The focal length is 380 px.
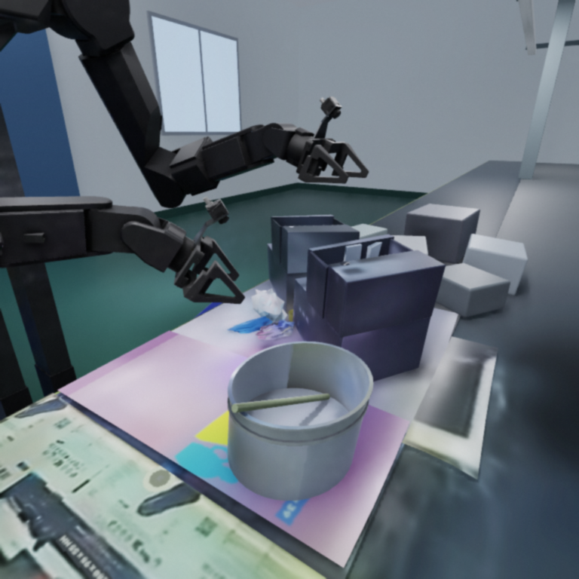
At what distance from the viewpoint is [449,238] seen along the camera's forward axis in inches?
36.10

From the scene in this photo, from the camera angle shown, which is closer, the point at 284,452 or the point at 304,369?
the point at 284,452

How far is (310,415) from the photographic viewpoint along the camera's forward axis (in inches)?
15.44

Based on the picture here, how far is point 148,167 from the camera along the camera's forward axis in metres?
0.849

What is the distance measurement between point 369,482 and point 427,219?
0.733 m

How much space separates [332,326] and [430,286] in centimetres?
12.6

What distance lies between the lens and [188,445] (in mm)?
389

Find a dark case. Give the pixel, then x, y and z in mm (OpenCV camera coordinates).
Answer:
(384, 314), at (111, 29, 442)

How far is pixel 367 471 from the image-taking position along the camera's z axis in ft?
1.178

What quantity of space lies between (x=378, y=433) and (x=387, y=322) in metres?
0.127

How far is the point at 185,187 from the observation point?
869mm

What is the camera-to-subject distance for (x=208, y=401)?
452 mm

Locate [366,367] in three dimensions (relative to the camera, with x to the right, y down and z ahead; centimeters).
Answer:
(7.3, 7.4, 35.8)

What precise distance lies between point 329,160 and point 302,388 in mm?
417

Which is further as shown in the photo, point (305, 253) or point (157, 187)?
point (157, 187)

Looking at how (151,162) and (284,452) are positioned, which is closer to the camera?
(284,452)

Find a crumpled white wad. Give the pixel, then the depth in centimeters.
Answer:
(264, 300), 64.7 centimeters

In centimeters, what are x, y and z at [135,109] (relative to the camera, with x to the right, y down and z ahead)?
(-30.4, -35.5, 74.5)

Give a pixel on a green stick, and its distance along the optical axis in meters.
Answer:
[252, 405], 0.304 meters

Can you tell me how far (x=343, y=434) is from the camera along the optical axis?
30.4 cm

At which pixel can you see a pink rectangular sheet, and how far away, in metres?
(168,411), 0.436 metres
